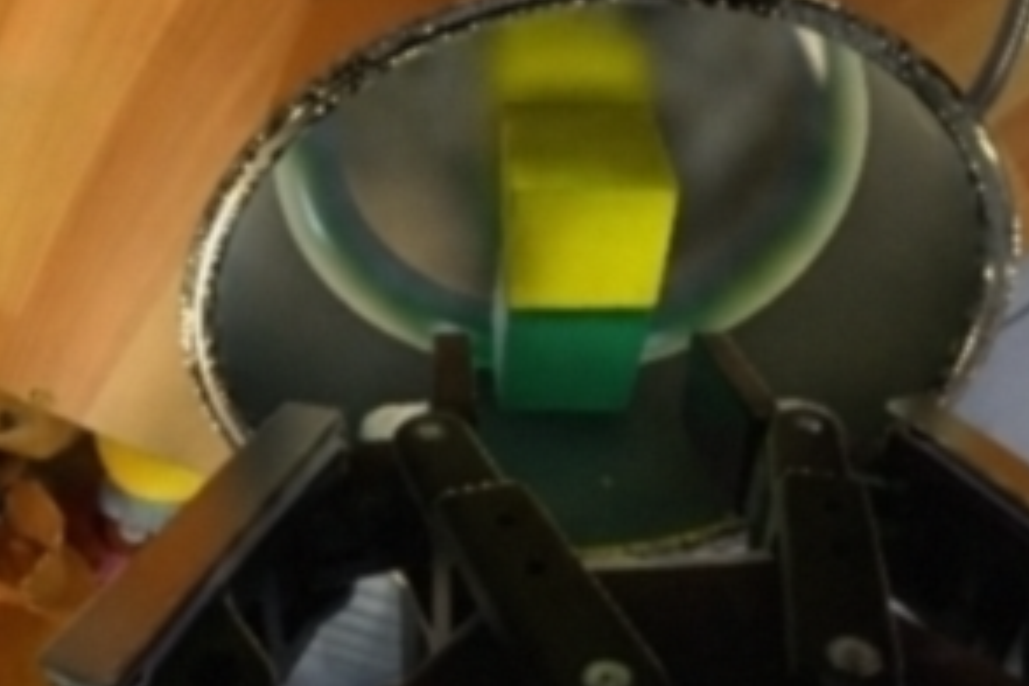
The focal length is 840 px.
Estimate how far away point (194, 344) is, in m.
0.118
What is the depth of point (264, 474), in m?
0.105
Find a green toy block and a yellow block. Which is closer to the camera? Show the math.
Green toy block: at (554, 348), depth ≈ 16.9 cm
Yellow block: at (614, 187), depth ≈ 14.0 cm
Compare the depths: 14.0 < 16.9
Closer to the camera: yellow block
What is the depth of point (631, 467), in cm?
18.4
